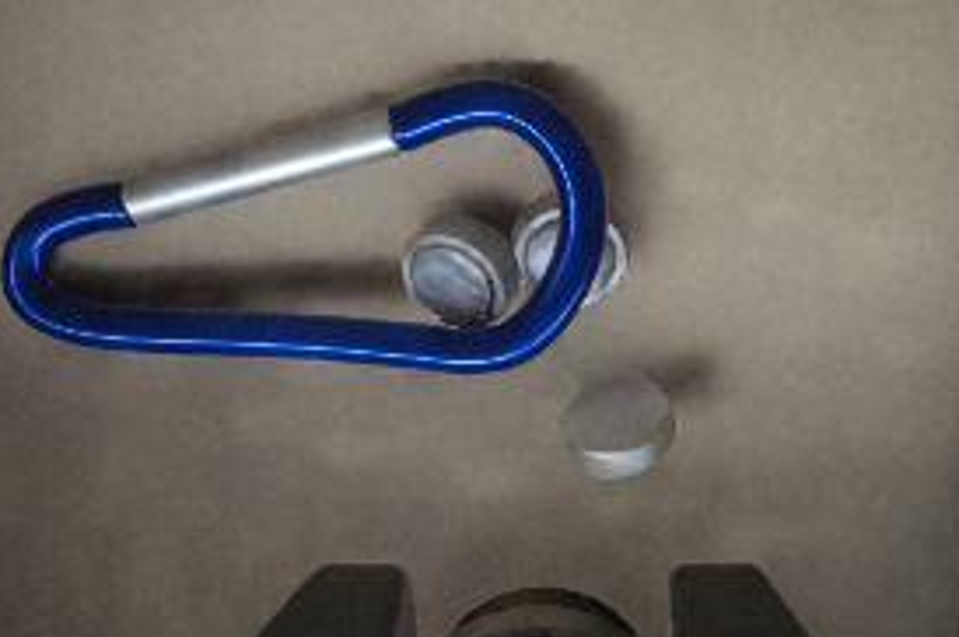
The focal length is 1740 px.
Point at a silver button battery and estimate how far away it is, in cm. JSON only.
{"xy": [481, 292], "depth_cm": 12.7}
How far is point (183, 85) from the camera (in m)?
0.124
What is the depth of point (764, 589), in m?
0.074
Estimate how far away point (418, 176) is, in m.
0.128
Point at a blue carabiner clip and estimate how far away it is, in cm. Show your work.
Location: (22, 281)
Opposite edges: (65, 342), (604, 191)
Apparent size = √((604 − 65)² + (342 − 191)²) = 560 px
True size ≈ 4.2 cm
Depth = focal length × true size / apparent size = 1740 × 4.2 / 560 = 13.1 cm
